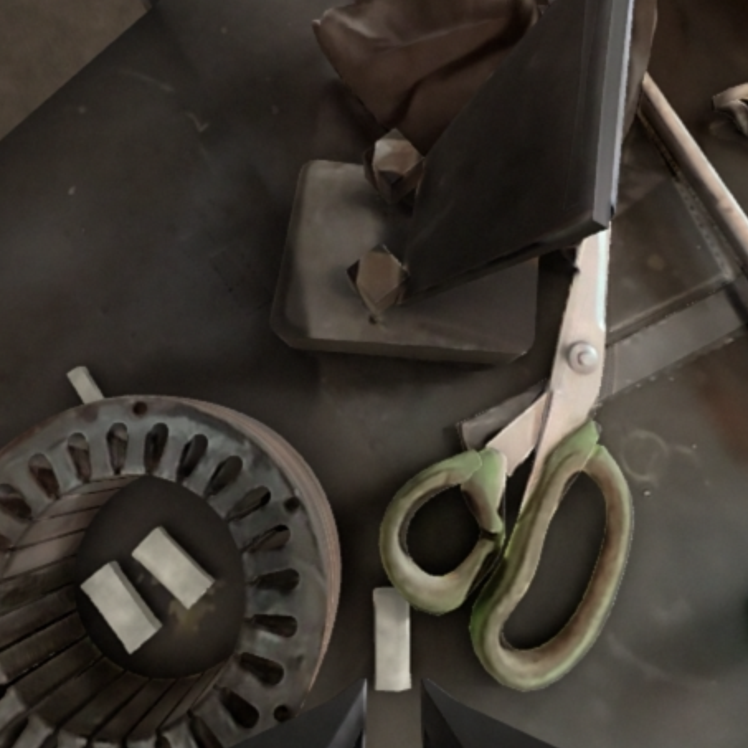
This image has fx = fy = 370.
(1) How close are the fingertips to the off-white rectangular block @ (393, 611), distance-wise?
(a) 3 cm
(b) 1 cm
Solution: (a) 3 cm
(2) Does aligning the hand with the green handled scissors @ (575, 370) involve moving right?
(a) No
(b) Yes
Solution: (b) Yes
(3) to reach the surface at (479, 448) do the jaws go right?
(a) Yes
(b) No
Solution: (a) Yes
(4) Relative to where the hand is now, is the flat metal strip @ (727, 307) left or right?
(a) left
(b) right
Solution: (b) right
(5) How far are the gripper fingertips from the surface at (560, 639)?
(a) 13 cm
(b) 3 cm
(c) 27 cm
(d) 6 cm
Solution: (d) 6 cm
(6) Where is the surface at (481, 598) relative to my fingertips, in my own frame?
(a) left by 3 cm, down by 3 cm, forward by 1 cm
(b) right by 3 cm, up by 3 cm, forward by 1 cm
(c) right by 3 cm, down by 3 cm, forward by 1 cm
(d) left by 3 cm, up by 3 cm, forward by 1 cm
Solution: (b) right by 3 cm, up by 3 cm, forward by 1 cm
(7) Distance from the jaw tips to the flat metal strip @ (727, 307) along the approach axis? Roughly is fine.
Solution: 1 cm
